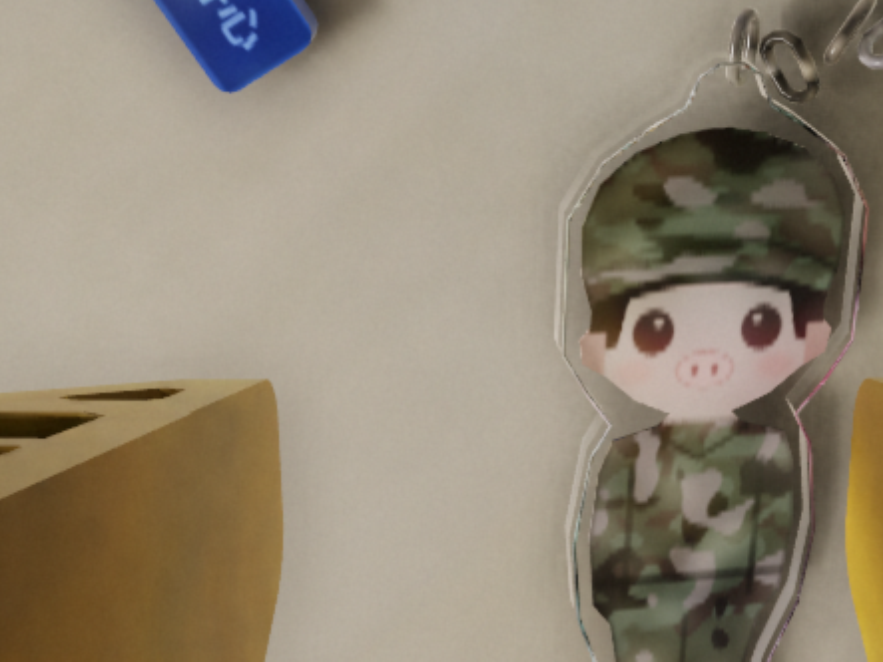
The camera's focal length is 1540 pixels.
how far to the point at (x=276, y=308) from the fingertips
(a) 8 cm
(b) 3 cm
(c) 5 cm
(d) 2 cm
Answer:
b
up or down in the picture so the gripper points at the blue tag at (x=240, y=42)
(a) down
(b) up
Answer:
b
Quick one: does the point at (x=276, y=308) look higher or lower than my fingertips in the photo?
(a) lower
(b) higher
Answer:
b
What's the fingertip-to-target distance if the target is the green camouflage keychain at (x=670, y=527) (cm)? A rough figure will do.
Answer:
3 cm
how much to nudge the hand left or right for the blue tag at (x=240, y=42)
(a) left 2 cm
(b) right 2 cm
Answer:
a
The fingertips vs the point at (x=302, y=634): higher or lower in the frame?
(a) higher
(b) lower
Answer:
a
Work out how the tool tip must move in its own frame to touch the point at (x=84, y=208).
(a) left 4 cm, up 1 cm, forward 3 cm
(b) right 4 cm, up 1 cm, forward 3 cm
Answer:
a
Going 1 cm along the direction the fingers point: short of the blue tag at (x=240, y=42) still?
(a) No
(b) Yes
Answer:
b
